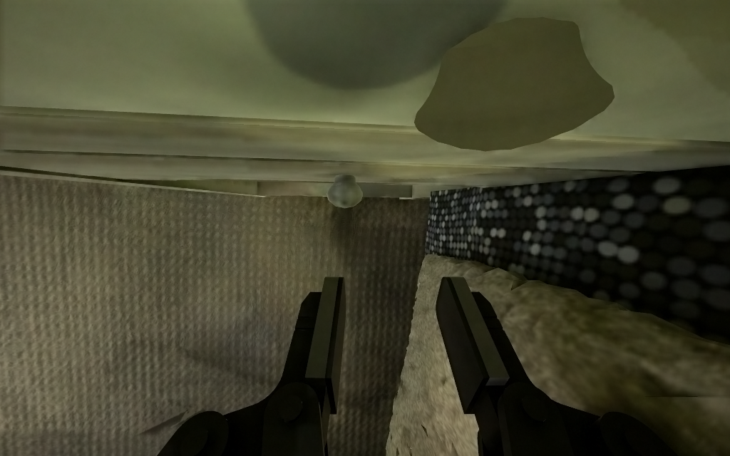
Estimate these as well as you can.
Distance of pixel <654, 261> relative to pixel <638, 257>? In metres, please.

Around 0.005 m

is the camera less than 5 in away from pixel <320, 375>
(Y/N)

Y

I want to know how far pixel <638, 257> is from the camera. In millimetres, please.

Around 105 mm

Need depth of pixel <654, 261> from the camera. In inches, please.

Around 3.9 in

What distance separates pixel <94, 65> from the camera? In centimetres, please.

Around 2.7 cm

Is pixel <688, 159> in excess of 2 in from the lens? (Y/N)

Y

